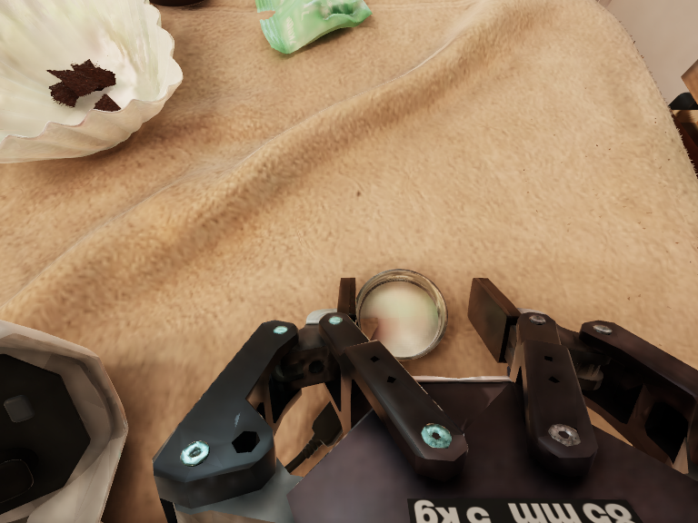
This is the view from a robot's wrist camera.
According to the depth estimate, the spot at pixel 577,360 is 0.114 metres from the camera.
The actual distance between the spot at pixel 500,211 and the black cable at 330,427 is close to 0.153 metres.
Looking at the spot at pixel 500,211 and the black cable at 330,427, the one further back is the spot at pixel 500,211.
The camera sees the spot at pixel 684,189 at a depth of 0.211 metres.
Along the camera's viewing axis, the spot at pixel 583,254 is 0.192 metres out.
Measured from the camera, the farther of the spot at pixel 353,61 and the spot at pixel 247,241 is the spot at pixel 353,61.
